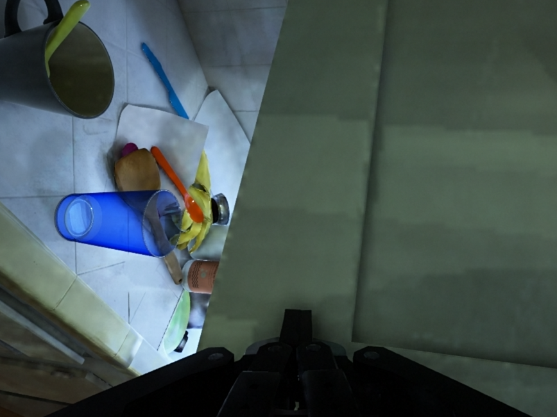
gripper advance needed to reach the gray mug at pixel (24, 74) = 23.5 cm
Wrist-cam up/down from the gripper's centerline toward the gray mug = up
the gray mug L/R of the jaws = left
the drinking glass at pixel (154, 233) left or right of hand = left
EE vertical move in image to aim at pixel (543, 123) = up
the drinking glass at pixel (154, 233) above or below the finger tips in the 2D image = above
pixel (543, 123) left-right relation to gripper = right
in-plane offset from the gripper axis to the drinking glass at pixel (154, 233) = left 20.9 cm; down 2.6 cm
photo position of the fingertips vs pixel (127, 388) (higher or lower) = higher
